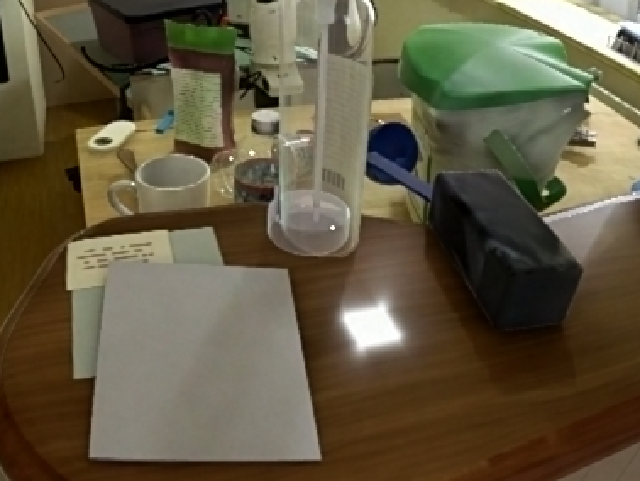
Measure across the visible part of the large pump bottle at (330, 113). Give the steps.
Real size ≈ 6.3 cm
Edges: (279, 111), (370, 116)
Apparent size = √((370 − 279)² + (116 − 111)²) = 91 px
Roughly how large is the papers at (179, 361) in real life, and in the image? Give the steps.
Real size ≈ 12.5 cm
Edges: (98, 359), (304, 366)
Apparent size = √((304 − 98)² + (366 − 359)²) = 206 px
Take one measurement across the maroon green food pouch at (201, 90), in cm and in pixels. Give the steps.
Real size ≈ 9.5 cm
Edges: (172, 92), (238, 89)
Apparent size = √((238 − 172)² + (92 − 89)²) = 66 px
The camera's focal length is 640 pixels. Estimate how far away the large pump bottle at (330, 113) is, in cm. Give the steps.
Distance from the camera = focal length × real size ÷ apparent size = 640 × 6.3 ÷ 91 = 44.3 cm
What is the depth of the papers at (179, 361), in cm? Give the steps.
Distance from the camera = focal length × real size ÷ apparent size = 640 × 12.5 ÷ 206 = 38.8 cm
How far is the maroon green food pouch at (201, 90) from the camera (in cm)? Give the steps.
Distance from the camera = focal length × real size ÷ apparent size = 640 × 9.5 ÷ 66 = 92.1 cm
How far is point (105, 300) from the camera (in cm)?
42.2
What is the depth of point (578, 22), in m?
1.831
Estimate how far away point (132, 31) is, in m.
1.547
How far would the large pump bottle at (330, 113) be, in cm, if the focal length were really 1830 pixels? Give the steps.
Distance from the camera = focal length × real size ÷ apparent size = 1830 × 6.3 ÷ 91 = 126.7 cm
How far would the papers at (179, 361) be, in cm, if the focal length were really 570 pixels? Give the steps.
Distance from the camera = focal length × real size ÷ apparent size = 570 × 12.5 ÷ 206 = 34.6 cm
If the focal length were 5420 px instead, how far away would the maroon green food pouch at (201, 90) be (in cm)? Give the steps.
Distance from the camera = focal length × real size ÷ apparent size = 5420 × 9.5 ÷ 66 = 780.2 cm
